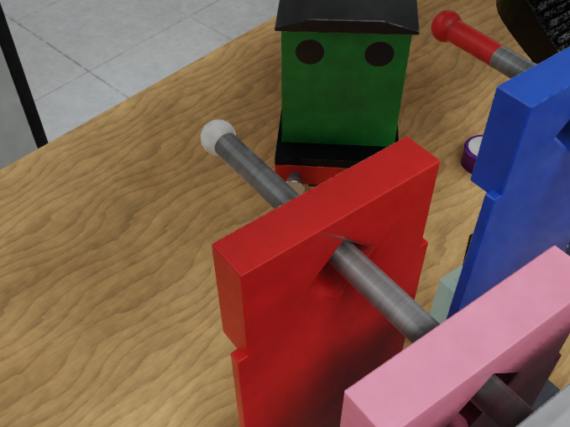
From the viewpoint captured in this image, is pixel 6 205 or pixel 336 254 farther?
pixel 6 205

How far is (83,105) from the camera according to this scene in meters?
1.854

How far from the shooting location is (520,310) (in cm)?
9.3

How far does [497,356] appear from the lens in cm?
8.8

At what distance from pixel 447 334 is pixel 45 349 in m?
0.197

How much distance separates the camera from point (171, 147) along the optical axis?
12.85 inches

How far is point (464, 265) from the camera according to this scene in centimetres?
15.5

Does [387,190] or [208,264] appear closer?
[387,190]

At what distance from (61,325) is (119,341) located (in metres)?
0.025

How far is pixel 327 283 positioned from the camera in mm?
121

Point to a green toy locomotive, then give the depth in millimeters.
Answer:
[370, 3], 236 millimeters

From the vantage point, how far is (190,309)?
0.262 meters

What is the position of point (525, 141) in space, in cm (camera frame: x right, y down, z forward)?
(4.5, -1.3, 13.0)

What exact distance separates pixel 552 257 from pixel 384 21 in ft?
0.482

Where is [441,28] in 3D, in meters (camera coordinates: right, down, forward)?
(0.035, -0.041, 0.155)

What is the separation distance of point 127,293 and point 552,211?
16.6cm

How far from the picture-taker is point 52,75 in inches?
76.68

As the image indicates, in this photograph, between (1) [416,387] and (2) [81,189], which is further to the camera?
(2) [81,189]
